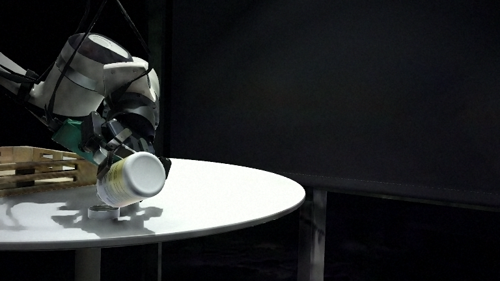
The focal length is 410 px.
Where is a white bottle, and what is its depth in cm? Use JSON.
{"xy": [140, 177], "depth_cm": 47.3}
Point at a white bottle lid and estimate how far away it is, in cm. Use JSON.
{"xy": [94, 214], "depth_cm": 52.6}
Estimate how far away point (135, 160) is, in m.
0.47
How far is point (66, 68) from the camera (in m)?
0.58
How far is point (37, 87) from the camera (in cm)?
69.5
